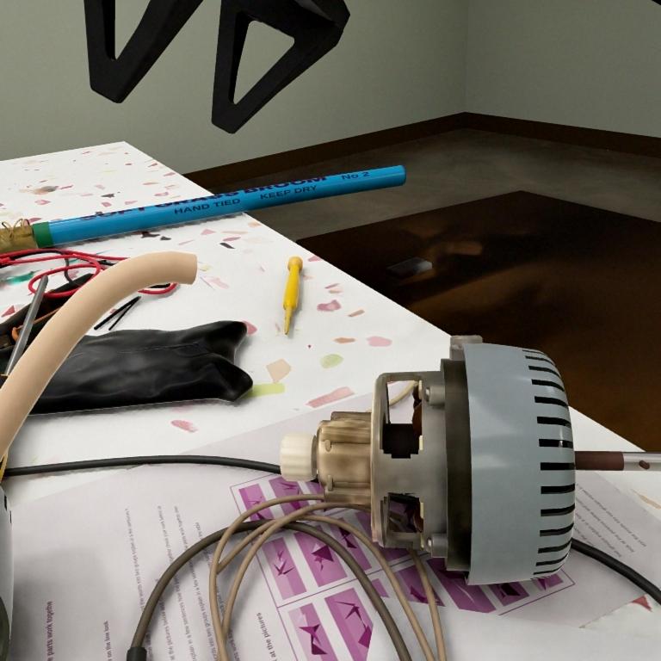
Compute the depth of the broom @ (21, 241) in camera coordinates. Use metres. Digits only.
0.684
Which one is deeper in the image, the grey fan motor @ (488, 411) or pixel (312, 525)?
pixel (312, 525)
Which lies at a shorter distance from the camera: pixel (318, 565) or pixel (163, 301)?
pixel (318, 565)
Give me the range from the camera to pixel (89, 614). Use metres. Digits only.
0.280
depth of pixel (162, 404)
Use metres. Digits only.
0.424
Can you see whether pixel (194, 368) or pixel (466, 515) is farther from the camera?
pixel (194, 368)
